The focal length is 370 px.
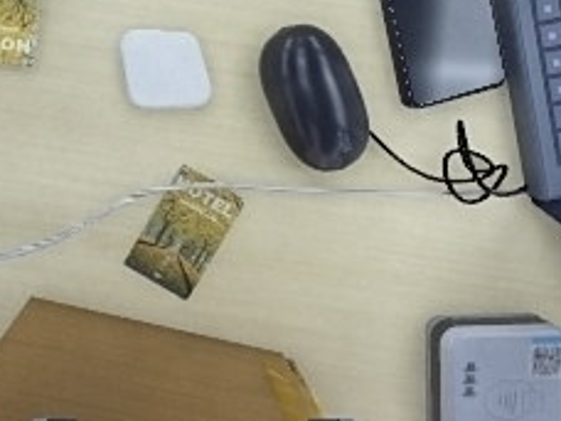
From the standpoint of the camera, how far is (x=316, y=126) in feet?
0.822

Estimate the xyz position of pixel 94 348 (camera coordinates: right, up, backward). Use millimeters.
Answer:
(-119, -84, -230)

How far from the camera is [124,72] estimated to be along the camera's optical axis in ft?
0.731

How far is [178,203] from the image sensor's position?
0.860ft

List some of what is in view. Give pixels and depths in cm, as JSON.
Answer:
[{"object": "black computer mouse", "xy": [316, 104], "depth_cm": 24.4}]

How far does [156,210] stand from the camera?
25.8 cm

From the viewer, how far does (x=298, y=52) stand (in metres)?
0.232

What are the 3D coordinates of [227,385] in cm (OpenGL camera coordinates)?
(-4.1, -10.0, -25.5)

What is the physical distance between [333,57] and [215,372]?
211mm

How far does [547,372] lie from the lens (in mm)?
349

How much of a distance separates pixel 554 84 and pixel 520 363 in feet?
0.613

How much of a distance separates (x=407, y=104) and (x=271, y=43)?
0.352 ft

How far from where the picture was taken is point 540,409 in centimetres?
35.4

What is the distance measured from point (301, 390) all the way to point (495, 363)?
0.438 ft

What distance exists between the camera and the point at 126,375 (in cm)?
22.3
